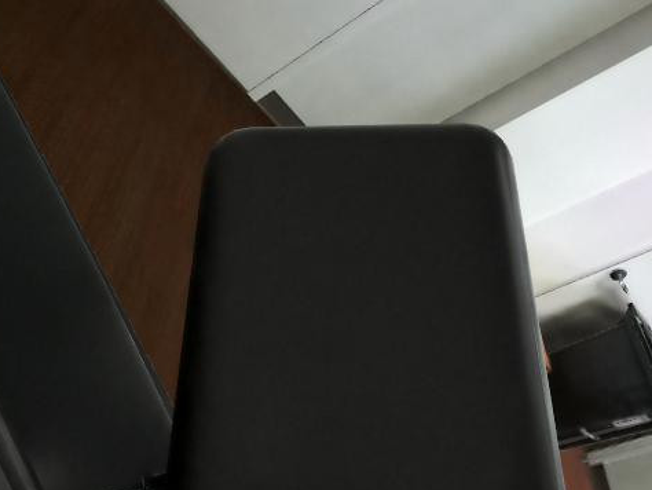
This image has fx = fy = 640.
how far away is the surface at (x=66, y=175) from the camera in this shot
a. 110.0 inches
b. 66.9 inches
b
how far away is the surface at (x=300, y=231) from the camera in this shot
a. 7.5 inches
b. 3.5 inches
b
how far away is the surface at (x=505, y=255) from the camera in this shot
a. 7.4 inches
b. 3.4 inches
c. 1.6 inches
b
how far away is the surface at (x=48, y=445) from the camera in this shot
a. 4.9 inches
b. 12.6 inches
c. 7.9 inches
c
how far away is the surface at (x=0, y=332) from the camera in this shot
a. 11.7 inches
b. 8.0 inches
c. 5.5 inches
b
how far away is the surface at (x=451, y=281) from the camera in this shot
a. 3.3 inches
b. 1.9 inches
a
